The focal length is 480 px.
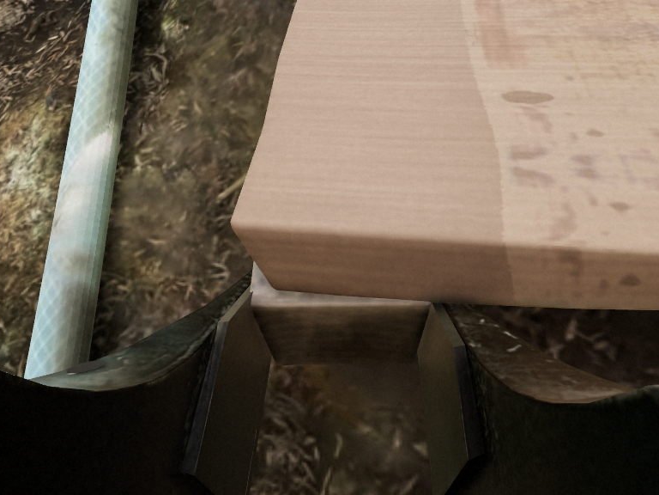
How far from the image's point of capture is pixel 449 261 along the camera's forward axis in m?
0.100

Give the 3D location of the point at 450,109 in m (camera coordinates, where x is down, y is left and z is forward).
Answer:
(-0.036, -0.032, 0.124)

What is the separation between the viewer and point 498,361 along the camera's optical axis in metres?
0.079

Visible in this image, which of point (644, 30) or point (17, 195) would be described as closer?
point (644, 30)

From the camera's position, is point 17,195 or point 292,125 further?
point 17,195

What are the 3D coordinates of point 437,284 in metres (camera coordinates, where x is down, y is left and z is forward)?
(0.008, -0.024, 0.105)

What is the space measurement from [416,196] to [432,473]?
0.228 feet

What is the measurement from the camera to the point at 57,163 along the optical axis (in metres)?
0.273

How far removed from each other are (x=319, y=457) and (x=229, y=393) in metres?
0.119

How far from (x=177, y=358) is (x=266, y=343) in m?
0.054

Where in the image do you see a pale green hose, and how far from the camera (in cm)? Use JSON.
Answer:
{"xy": [66, 285], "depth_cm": 21.8}

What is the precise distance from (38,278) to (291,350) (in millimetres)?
181

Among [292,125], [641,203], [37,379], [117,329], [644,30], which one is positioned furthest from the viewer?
[117,329]

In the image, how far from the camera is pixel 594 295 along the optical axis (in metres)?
0.101

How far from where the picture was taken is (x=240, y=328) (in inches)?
4.13

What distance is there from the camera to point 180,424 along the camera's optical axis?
8.0cm

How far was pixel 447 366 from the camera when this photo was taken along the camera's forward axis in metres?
0.094

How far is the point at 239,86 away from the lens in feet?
0.841
